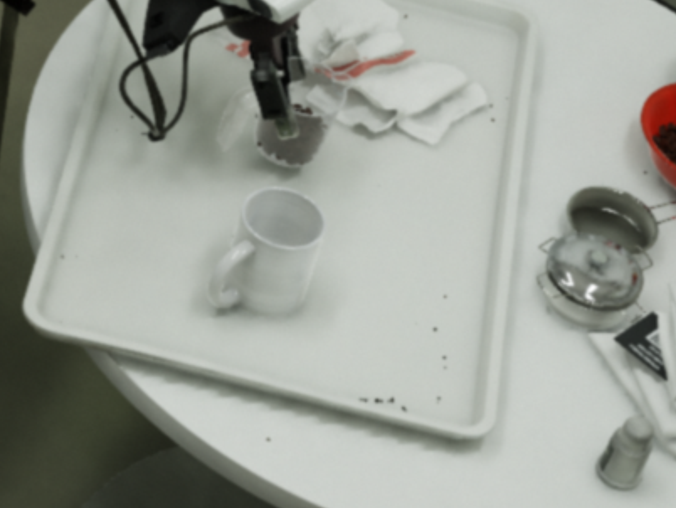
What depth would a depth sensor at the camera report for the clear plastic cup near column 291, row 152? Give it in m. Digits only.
2.67

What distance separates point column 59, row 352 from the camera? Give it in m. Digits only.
3.45

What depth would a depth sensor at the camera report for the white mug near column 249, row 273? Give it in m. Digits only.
2.53

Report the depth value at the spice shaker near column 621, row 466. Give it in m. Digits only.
2.50

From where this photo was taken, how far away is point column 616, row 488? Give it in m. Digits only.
2.52

